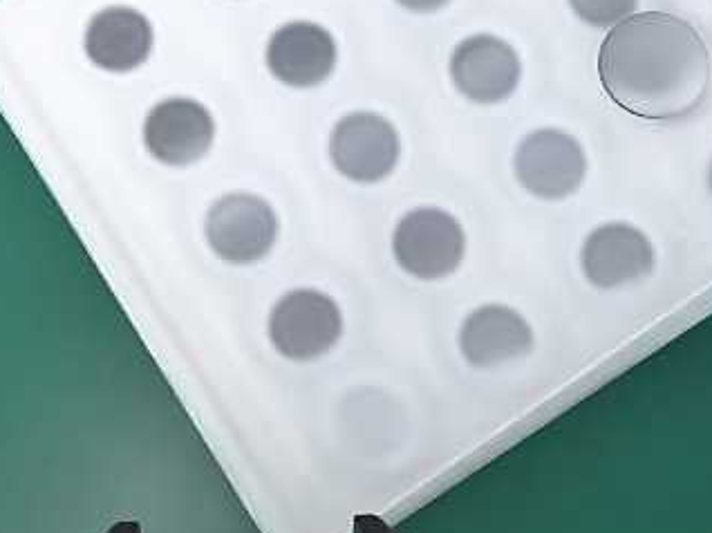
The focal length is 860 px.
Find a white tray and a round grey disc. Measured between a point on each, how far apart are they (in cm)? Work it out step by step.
White tray: pixel (386, 182), depth ≈ 15.7 cm
Round grey disc: pixel (650, 63), depth ≈ 15.7 cm
Offset in the image plane ≈ 5.3 cm
Depth offset = 15.7 - 15.7 = 0.0 cm
Total distance = sqrt(offset in the image plane^2 + depth offset^2) = sqrt(5.3^2 + 0.0^2) = 5.3 cm
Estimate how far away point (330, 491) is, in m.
0.15
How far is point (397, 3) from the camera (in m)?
0.16
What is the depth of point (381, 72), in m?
0.16
